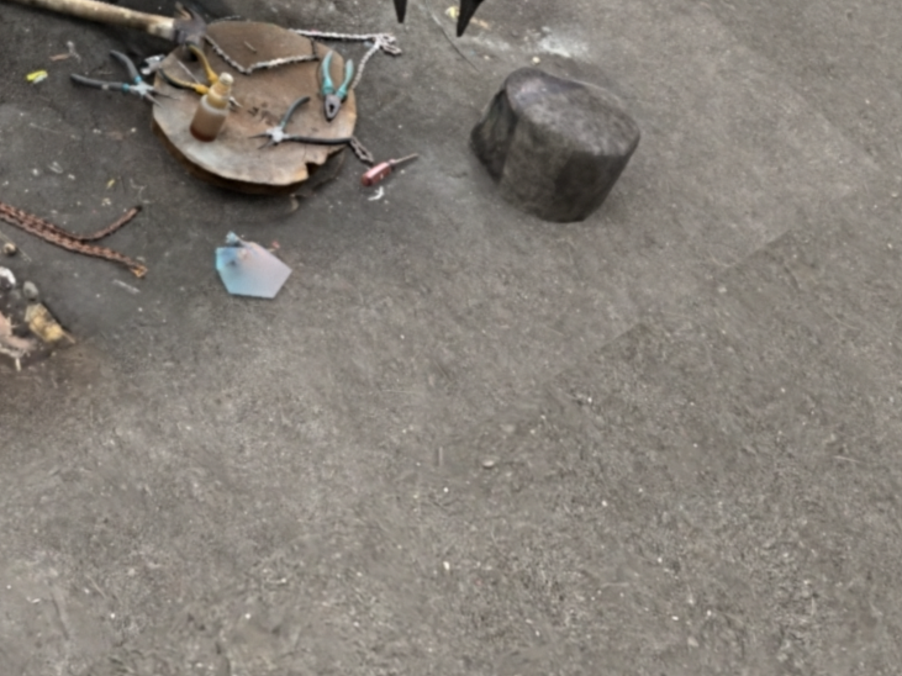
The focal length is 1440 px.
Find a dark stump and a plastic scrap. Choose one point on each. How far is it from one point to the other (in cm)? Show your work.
Dark stump: at (547, 136), depth ≈ 212.9 cm
Plastic scrap: at (248, 279), depth ≈ 182.1 cm
Gap across the image ≈ 46.0 cm
Depth gap = 212.9 - 182.1 = 30.8 cm
Straight-line distance = sqrt(gap across the image^2 + depth gap^2) = sqrt(46.0^2 + 30.8^2) = 55.4 cm
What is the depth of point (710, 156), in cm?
253.9
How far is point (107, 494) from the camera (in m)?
1.539
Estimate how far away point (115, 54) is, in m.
2.019
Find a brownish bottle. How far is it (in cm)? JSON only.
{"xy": [207, 132], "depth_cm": 189.5}
